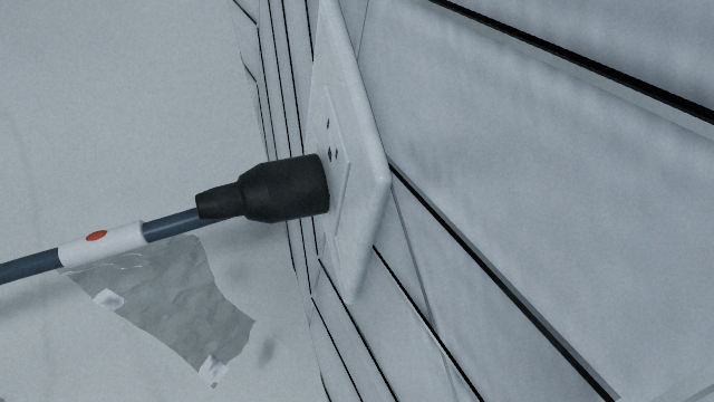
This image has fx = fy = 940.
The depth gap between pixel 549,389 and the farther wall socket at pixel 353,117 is 0.112 m.
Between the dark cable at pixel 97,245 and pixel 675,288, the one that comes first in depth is pixel 675,288.
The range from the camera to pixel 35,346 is 0.569 m.
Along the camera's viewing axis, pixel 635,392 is 0.163 m out.
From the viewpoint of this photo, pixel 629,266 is 0.156 m away.
